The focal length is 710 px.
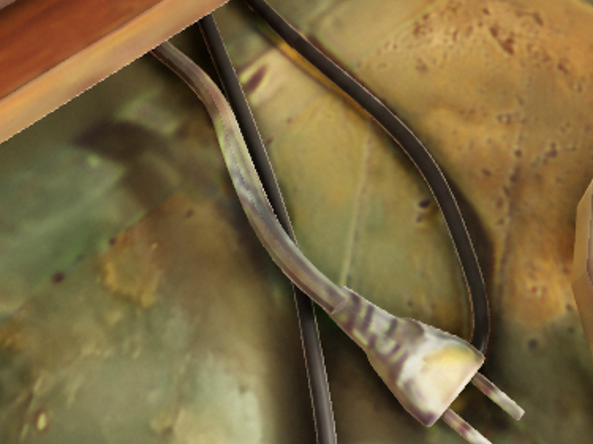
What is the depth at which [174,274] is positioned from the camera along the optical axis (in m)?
0.228

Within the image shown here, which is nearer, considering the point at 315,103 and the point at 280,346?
the point at 280,346

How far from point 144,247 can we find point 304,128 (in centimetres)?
6.6

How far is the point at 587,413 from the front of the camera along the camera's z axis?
196 millimetres

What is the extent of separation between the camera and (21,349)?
0.226 meters

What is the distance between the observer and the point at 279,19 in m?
0.249

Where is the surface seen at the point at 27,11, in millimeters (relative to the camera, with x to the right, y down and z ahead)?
(-76, -59, 202)

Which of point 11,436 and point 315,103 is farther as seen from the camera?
point 315,103

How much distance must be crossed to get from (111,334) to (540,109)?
156 millimetres

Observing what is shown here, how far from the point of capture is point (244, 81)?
249 millimetres

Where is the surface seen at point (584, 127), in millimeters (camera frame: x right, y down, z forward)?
(93, -31, 226)

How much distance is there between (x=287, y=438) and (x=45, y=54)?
0.128m

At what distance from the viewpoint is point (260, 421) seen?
20.8cm

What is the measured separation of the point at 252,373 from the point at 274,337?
0.042 feet

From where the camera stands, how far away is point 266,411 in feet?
0.684

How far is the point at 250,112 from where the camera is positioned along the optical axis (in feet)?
0.780

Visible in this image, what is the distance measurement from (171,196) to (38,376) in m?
0.070

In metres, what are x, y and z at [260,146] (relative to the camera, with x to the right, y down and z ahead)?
(-0.012, -0.025, 0.231)

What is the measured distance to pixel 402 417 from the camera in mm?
203

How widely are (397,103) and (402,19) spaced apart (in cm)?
3.3
